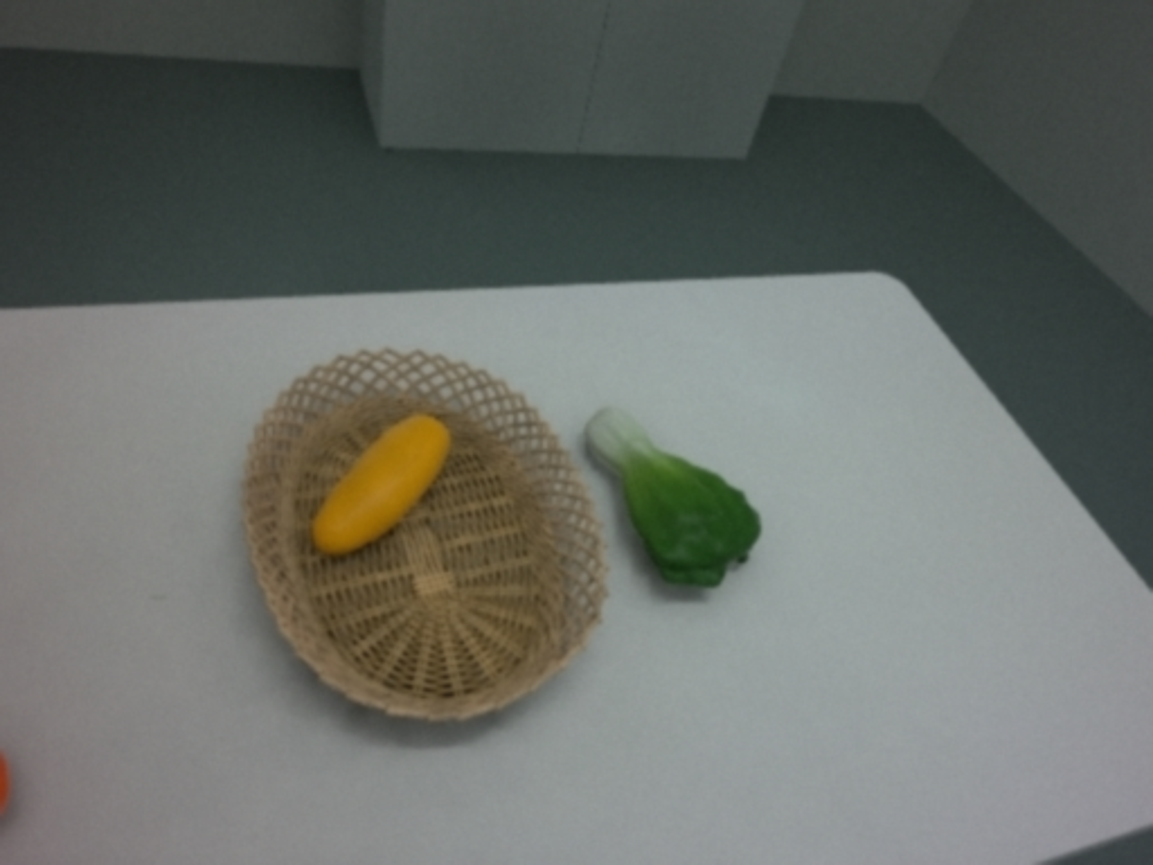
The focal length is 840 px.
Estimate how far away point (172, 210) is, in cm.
202.3
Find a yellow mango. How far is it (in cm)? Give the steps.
Position in the image: (368, 487)
Opposite edges: (326, 551), (438, 420)
Apparent size = √((438 - 326)² + (551 - 420)²) = 172 px
True size ≈ 12.4 cm
Distance = focal length · true size / apparent size = 840 · 12.4 / 172 = 60.6 cm
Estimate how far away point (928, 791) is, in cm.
56.6
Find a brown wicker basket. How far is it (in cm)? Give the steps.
Position in the image: (456, 616)
Opposite edges: (270, 610), (569, 451)
Apparent size = √((569 - 270)² + (610 - 451)²) = 339 px
True size ≈ 23.8 cm
Distance = focal length · true size / apparent size = 840 · 23.8 / 339 = 59.0 cm
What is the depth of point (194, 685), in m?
0.517
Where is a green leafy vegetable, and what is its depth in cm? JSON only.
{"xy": [665, 487], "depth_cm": 63.3}
